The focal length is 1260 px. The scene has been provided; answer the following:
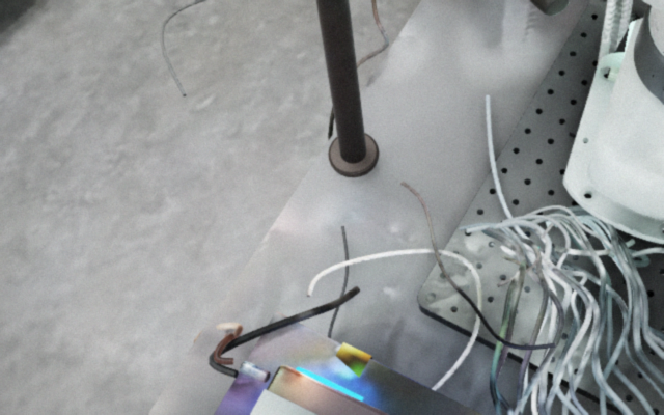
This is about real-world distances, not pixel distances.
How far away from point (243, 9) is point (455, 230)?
52.34 inches

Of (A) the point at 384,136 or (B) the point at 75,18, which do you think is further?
(B) the point at 75,18

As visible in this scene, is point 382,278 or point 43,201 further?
point 43,201

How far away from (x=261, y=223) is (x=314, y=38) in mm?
392

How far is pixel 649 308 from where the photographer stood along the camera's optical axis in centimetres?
116.7

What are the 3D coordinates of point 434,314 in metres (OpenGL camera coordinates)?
(0.097, -0.102, -1.189)

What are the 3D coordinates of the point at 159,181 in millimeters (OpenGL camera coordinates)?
(-319, 49, -2318)

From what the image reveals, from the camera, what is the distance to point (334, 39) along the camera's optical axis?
107.0 centimetres

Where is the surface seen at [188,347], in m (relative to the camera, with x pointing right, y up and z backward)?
(-0.250, -0.242, -2.182)

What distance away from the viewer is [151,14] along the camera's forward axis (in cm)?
246.8

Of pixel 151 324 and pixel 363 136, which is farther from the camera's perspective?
pixel 151 324

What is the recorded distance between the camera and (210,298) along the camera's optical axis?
221.5cm

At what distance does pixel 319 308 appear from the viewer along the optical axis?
1.116 metres

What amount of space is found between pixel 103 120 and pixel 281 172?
365 mm

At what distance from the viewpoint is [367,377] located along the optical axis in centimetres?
108.6

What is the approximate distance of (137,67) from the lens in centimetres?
242.1

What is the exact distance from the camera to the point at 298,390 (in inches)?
41.10

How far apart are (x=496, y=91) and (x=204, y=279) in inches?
41.03

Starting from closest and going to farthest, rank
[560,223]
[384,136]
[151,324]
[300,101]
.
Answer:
[560,223] < [384,136] < [151,324] < [300,101]

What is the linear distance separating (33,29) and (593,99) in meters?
1.532

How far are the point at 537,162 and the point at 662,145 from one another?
0.158m

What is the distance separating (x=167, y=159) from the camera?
91.92 inches

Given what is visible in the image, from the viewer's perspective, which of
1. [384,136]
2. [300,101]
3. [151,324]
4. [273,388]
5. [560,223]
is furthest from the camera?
[300,101]
